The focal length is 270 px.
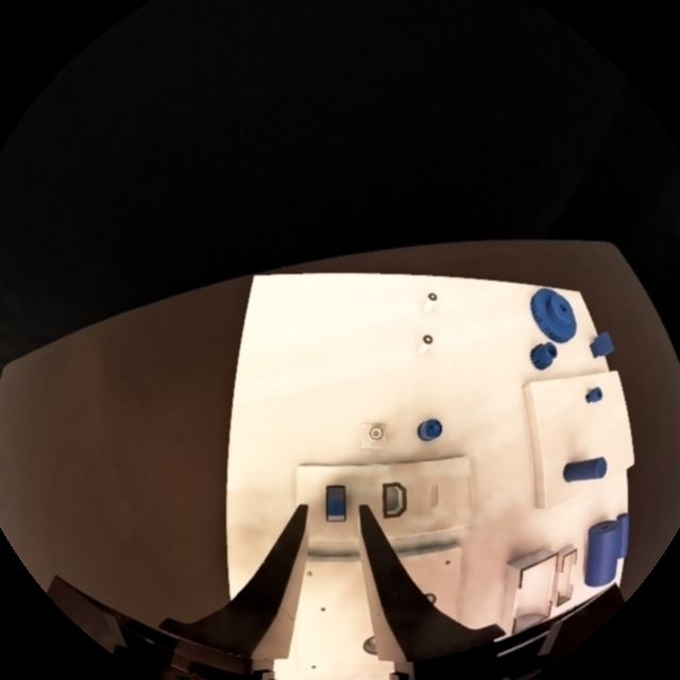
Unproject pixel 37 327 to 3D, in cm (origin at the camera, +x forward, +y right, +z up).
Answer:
(51.0, -108.3, 4.4)

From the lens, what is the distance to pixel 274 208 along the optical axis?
0.55 meters

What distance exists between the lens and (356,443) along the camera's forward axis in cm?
17.1

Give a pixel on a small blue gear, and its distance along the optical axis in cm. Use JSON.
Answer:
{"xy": [546, 357], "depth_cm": 18.1}

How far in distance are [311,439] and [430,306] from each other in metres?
0.14

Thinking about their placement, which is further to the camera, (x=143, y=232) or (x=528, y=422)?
(x=143, y=232)

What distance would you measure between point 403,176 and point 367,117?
18.7 centimetres

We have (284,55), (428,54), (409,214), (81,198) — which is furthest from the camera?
(409,214)

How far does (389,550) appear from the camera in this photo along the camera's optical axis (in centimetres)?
7.4

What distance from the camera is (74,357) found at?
200 mm

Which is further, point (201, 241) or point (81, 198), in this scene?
point (201, 241)

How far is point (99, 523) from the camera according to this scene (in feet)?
0.42

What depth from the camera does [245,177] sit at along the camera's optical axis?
46.1 cm

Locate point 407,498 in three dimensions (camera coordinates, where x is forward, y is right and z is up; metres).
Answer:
(0.146, 0.043, -0.101)

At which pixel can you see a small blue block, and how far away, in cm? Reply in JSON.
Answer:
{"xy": [337, 506], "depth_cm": 13.1}

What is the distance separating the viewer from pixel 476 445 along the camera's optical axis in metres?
0.17

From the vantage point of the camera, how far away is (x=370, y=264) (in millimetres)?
250

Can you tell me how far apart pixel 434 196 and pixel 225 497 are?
0.76 meters

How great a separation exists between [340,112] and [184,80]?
0.30m

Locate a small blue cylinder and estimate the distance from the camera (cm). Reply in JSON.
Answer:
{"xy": [597, 469], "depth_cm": 10.8}
